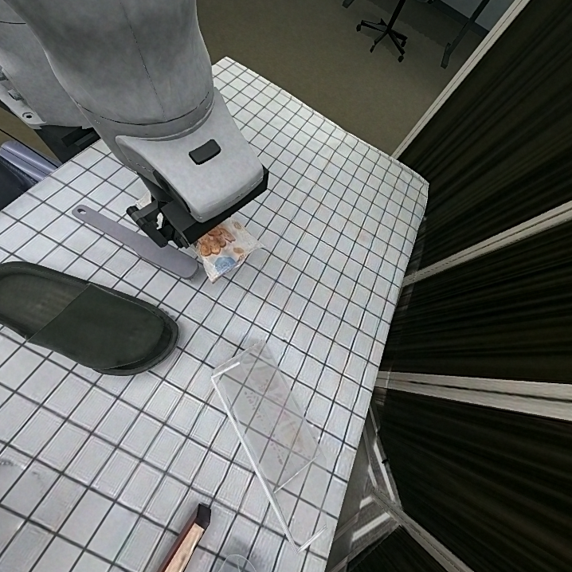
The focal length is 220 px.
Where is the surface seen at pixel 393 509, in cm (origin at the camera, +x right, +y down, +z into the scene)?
(43.1, 88.6, 88.4)

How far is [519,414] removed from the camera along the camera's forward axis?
490 mm

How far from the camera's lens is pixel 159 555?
277 millimetres

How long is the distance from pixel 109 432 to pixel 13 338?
19.2 centimetres

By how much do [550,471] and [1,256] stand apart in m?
1.070

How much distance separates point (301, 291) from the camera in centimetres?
43.7

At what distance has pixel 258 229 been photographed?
0.457 m

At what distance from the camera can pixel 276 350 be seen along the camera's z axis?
1.275 feet

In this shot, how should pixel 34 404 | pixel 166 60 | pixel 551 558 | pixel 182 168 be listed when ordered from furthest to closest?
pixel 551 558
pixel 34 404
pixel 182 168
pixel 166 60

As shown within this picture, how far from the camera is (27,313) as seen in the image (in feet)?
1.010

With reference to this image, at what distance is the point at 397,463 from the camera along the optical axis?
2.854 ft

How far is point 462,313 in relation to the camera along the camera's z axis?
74.6 cm

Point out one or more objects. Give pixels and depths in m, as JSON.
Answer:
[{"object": "clear plastic holder", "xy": [263, 393], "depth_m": 0.273}, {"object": "slipper", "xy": [89, 314], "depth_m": 0.286}, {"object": "folding fan", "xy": [177, 565], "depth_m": 0.259}]

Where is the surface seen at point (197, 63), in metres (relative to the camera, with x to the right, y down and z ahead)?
(-0.050, -0.128, 0.121)

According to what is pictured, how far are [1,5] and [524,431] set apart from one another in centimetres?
115.0

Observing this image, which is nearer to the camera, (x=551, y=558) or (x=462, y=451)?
(x=551, y=558)

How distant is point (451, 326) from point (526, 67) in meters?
0.752

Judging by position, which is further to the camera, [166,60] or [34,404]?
[34,404]
